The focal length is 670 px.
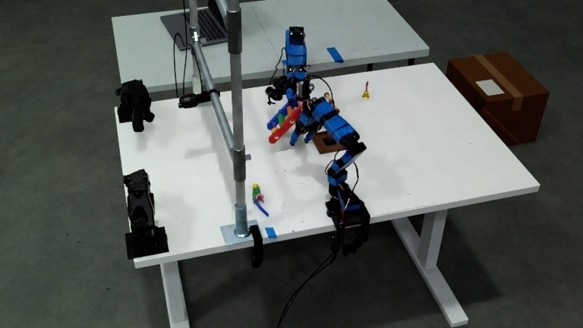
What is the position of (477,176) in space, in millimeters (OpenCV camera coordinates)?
(573, 39, 2054)

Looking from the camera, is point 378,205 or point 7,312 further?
point 7,312

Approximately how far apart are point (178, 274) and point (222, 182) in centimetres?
48.6

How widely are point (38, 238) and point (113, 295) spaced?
497mm

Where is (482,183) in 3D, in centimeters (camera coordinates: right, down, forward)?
(58.2, 5.9, 202.9)

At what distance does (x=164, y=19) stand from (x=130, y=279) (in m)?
1.098

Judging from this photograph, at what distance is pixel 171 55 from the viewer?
2.623 meters

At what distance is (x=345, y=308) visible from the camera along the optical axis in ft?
8.466

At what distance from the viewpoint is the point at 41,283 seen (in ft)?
8.742

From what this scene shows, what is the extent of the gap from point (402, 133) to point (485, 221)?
0.962m

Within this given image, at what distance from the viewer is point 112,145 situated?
3382 mm

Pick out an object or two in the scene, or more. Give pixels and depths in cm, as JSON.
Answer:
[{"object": "blue bar", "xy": [270, 124], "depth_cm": 214.0}, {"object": "toy bird", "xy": [257, 193], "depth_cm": 194.3}]

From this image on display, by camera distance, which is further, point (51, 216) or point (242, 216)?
point (51, 216)

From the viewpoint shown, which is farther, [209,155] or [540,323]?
[540,323]

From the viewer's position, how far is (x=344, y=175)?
74.22 inches

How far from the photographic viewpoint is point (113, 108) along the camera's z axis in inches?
143.27

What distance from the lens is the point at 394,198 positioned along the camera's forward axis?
1971mm

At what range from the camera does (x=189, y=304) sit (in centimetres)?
258.8
